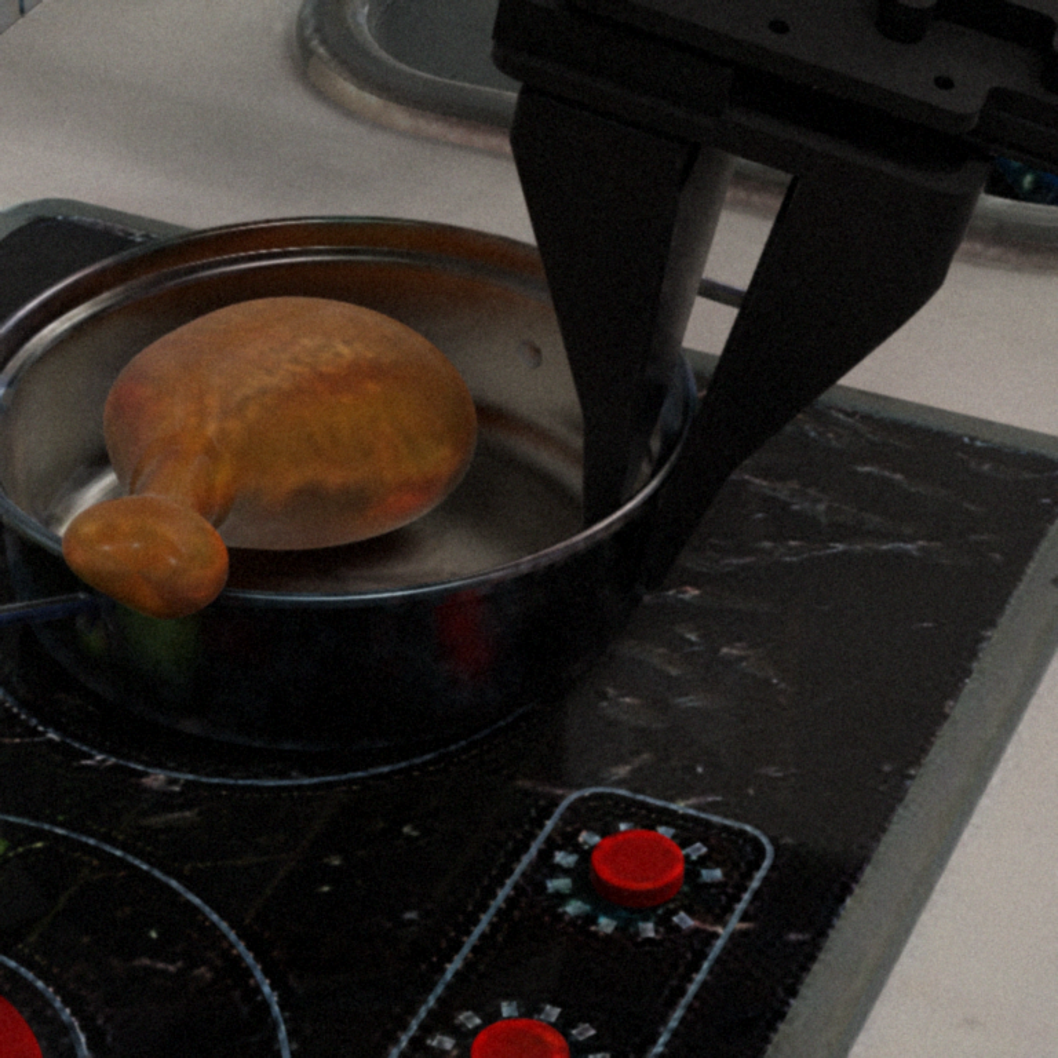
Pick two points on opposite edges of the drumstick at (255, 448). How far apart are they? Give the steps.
True span ≈ 3.5 cm
Endpoints: (201, 316), (297, 549)
Apparent span = √((297 − 201)² + (549 − 316)²) = 252 px
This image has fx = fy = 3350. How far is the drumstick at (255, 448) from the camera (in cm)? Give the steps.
Distance from the camera = focal length × true span / apparent span = 3350 × 3.5 / 252 = 46.5 cm
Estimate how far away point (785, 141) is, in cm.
39.1
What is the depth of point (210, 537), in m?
0.41
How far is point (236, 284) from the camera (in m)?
0.50
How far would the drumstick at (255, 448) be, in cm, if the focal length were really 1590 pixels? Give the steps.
Distance from the camera = focal length × true span / apparent span = 1590 × 3.5 / 252 = 22.1 cm
